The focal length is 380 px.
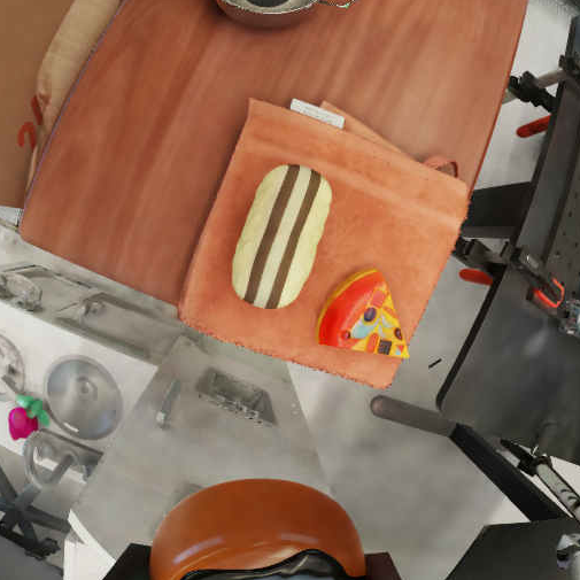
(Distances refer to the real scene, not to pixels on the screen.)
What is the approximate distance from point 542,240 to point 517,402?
0.191m

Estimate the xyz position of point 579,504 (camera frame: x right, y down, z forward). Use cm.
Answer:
(32.4, 23.4, 28.4)

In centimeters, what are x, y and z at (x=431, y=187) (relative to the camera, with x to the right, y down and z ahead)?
(10.3, -7.5, 25.7)

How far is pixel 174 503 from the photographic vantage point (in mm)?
269

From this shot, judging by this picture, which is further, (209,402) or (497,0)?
(209,402)

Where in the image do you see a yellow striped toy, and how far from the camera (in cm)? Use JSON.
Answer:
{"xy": [281, 247], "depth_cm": 20.5}

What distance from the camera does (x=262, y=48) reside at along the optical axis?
0.258m

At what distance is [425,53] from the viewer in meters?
0.271

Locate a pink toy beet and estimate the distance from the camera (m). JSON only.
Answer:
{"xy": [25, 420], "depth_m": 0.532}

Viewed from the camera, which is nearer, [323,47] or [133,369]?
[323,47]

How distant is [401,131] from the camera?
0.918 feet

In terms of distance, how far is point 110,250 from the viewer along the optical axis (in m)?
0.269

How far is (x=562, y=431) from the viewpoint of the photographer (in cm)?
40.2

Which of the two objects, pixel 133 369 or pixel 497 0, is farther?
pixel 133 369

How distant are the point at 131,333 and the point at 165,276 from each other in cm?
49.0

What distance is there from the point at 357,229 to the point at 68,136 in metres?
0.239

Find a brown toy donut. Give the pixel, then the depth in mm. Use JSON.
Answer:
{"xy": [301, 543], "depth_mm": 69}

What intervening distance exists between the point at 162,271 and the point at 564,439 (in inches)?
21.55

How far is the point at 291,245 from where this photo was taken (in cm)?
20.7

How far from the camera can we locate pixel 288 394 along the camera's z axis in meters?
0.698
